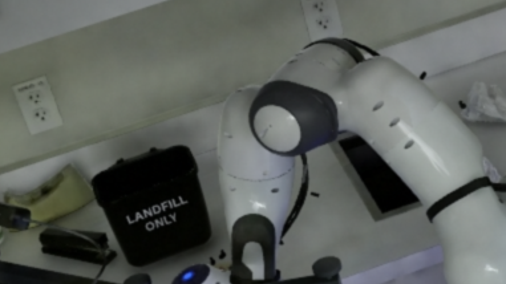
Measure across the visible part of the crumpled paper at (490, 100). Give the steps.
Physical span ≈ 6.9 cm
Endpoints: (490, 86), (490, 121)
Span in the image = 121 − 86 = 35 px
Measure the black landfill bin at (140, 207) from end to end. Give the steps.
Physical span ≈ 19.8 cm
Endpoints: (136, 155), (173, 255)
Span in the image = √((173 − 136)² + (255 − 155)²) = 107 px
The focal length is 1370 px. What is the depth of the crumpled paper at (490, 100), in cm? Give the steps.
Distance = focal length × physical span / span in the image = 1370 × 6.9 / 35 = 270.1 cm
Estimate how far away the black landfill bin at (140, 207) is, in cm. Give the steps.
Distance = focal length × physical span / span in the image = 1370 × 19.8 / 107 = 253.5 cm
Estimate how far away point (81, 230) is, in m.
2.697
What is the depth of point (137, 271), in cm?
252.9
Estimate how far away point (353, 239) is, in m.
2.459
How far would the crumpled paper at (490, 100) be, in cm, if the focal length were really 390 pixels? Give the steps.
Distance = focal length × physical span / span in the image = 390 × 6.9 / 35 = 76.9 cm
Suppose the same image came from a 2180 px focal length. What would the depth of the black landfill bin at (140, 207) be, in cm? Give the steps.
Distance = focal length × physical span / span in the image = 2180 × 19.8 / 107 = 403.4 cm
